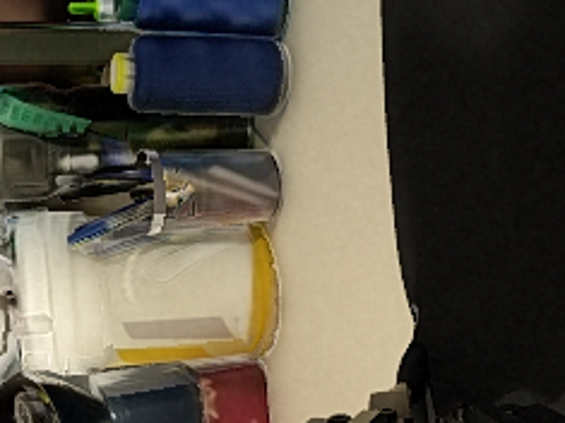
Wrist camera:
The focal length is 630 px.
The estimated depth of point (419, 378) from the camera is 8.7 inches.
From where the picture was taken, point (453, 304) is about 8.5 inches away.
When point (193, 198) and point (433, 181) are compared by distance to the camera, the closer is point (433, 181).
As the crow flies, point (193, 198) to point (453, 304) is 9.0 inches.
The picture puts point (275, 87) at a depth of 16.1 inches.
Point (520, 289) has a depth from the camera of 7.4 inches.
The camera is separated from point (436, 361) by 8.8 inches.
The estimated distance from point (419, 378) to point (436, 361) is 0.4 inches.
